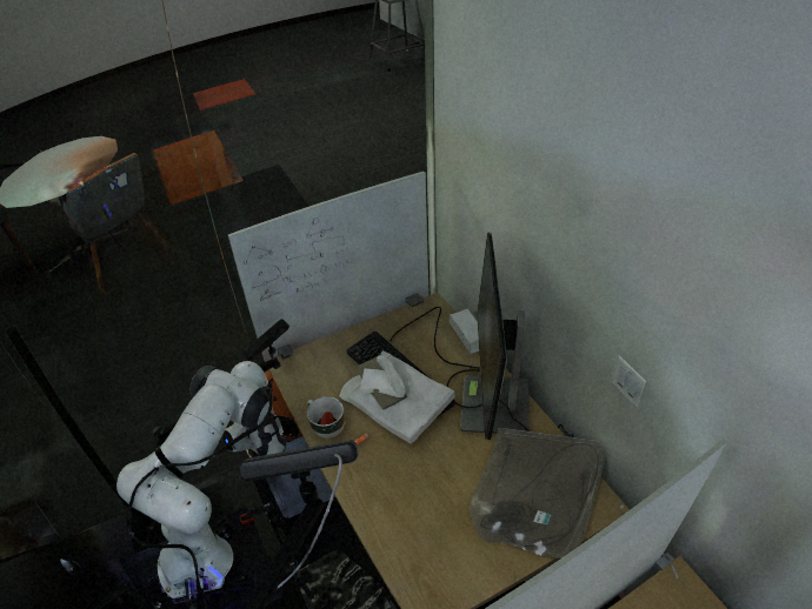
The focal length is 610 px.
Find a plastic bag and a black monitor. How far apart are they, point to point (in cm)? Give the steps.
Plastic bag: at (539, 503), depth: about 175.2 cm
Black monitor: at (491, 362), depth: about 168.0 cm
Difference across the image: about 44.0 cm
Depth difference = 175.2 - 168.0 = 7.2 cm
Total distance = sqrt(difference across the image^2 + depth difference^2) = sqrt(44.0^2 + 7.2^2) = 44.6 cm
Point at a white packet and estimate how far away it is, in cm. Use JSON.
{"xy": [381, 377], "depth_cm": 204.8}
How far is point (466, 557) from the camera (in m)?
1.666
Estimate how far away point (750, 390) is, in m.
1.254
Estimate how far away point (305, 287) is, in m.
2.113
